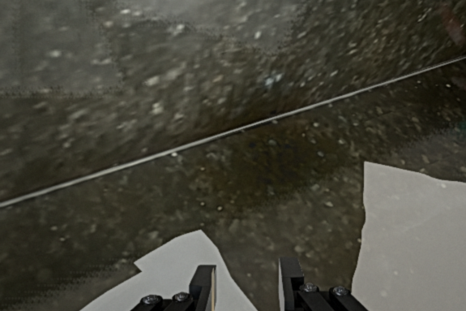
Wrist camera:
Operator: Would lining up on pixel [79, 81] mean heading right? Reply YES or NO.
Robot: NO
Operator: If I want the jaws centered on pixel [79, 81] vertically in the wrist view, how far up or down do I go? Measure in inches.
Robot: 3in up
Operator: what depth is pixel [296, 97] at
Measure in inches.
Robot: 20in
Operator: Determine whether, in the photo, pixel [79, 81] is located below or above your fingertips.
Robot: Above
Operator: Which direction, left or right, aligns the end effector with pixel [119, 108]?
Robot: Left
